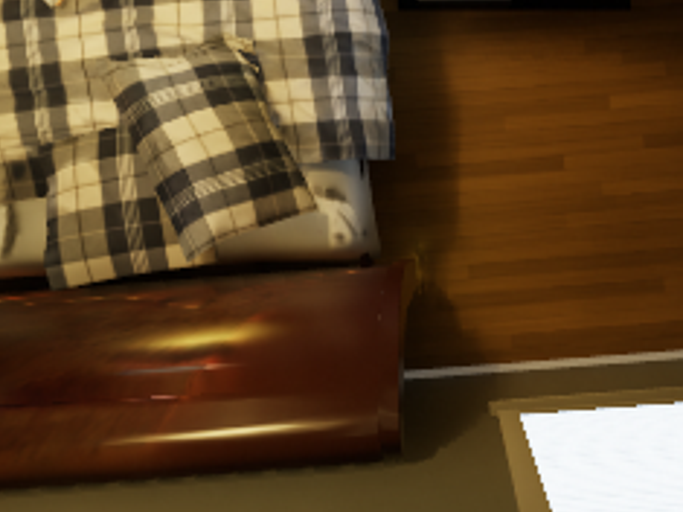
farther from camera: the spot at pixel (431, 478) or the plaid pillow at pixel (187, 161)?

The plaid pillow at pixel (187, 161) sits farther back.

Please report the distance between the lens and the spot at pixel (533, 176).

That's 322 centimetres.

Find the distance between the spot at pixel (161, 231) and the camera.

It's roughly 264 centimetres from the lens.

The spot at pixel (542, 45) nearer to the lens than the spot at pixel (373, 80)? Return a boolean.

false

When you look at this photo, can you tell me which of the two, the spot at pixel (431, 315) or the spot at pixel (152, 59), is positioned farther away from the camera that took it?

Farther: the spot at pixel (431, 315)

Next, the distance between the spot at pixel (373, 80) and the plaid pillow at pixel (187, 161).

Estimated: 68 centimetres.

